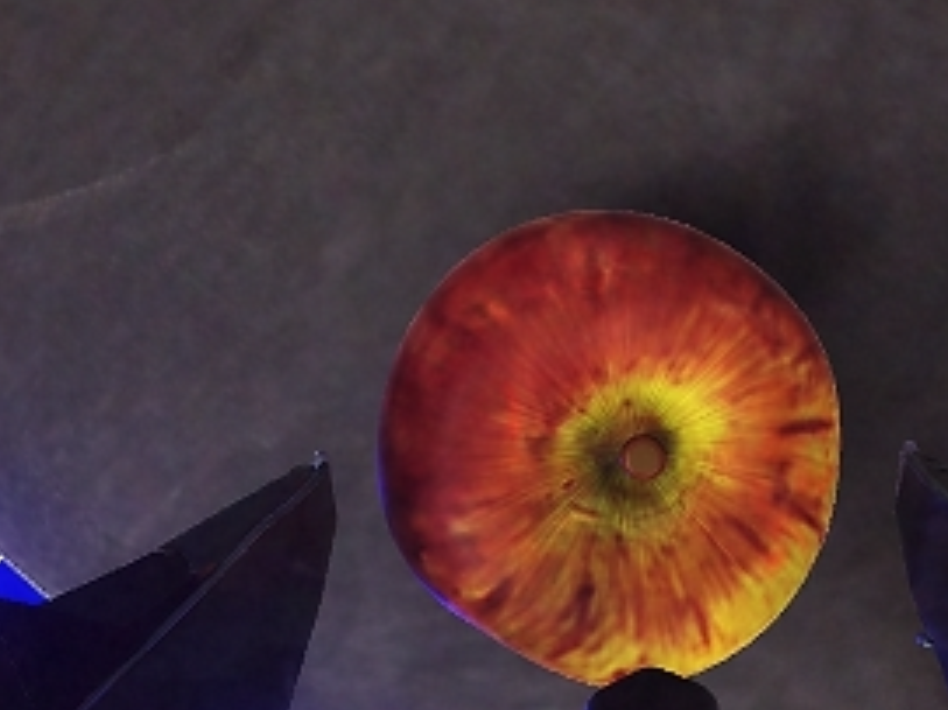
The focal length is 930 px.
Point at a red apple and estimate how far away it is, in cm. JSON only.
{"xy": [610, 459], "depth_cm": 12.3}
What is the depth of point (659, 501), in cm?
11.9
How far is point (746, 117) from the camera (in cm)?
17.4
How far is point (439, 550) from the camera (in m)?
0.114
